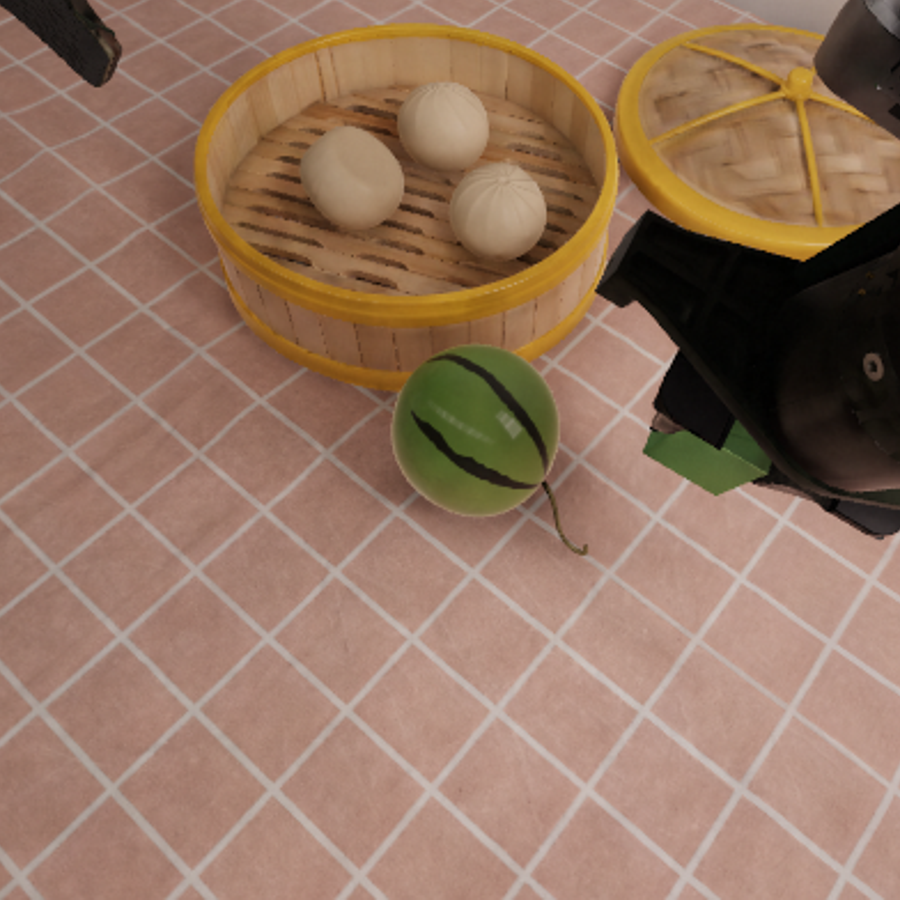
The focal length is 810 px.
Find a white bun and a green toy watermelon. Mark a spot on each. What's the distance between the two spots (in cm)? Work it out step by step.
White bun: pixel (345, 180), depth ~ 40.5 cm
Green toy watermelon: pixel (503, 407), depth ~ 32.9 cm
Offset across the image ~ 14.3 cm
Depth offset = 40.5 - 32.9 = 7.6 cm
Total distance = sqrt(offset across the image**2 + depth offset**2) = sqrt(14.3**2 + 7.6**2) = 16.2 cm
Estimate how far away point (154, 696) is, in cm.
33.3
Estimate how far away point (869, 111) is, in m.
0.21
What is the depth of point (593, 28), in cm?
59.7
